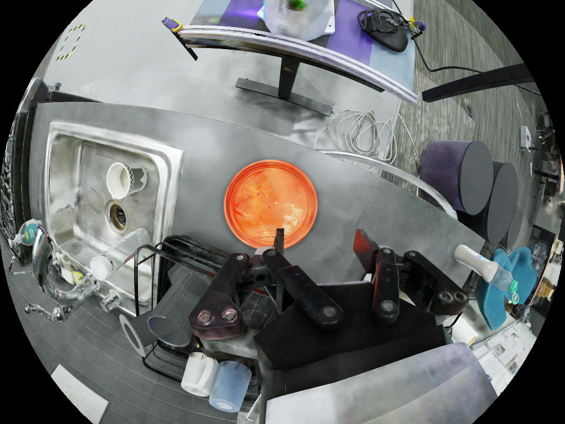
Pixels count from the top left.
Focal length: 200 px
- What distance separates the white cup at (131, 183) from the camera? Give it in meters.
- 0.351 m, roughly.
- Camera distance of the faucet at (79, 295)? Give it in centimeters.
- 27.9 cm from the camera.
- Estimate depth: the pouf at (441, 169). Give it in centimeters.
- Roughly 97.0 cm.
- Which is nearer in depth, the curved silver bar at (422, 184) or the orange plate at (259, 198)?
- That would be the orange plate.
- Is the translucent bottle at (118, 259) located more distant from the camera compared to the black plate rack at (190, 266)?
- Yes.
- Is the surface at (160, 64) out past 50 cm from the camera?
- Yes.
